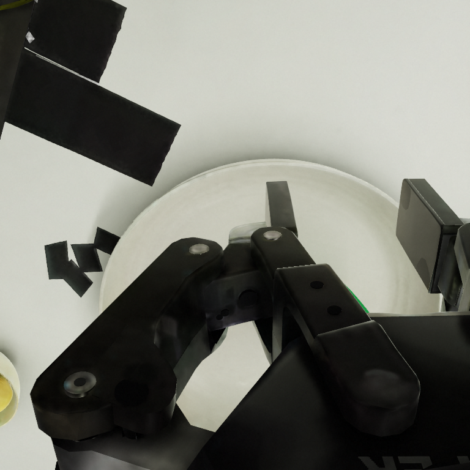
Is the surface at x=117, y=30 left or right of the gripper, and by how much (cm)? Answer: left 11.2 cm
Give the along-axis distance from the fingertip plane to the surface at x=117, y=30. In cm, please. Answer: approximately 17.6 cm
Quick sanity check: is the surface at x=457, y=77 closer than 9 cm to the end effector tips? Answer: no
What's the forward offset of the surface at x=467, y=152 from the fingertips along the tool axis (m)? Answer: approximately 0.182 m
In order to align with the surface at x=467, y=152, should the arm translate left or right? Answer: right
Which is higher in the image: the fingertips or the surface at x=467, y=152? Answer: the surface at x=467, y=152
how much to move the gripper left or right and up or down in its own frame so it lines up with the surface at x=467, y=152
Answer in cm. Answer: right 12.2 cm, down 4.2 cm
